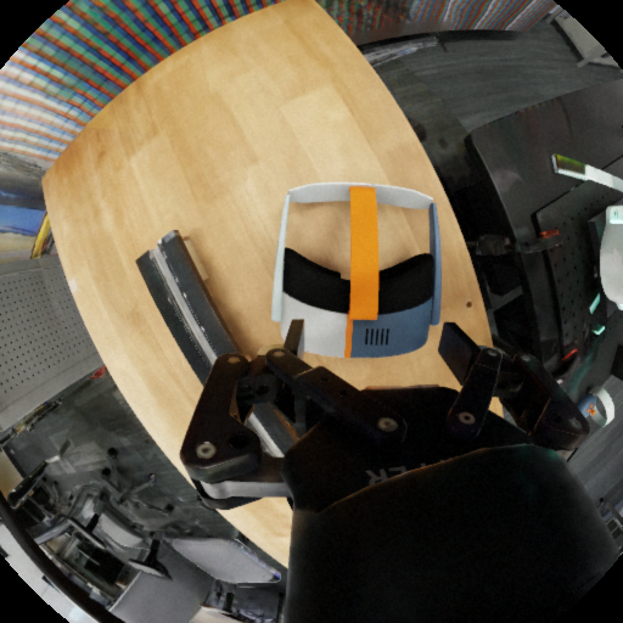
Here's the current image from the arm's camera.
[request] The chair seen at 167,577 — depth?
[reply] 77.9 centimeters
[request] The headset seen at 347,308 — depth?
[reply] 24.8 centimeters
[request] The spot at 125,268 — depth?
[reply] 33.9 centimeters
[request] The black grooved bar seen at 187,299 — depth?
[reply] 28.4 centimeters
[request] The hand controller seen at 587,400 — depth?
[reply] 33.4 centimeters
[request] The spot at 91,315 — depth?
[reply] 36.1 centimeters
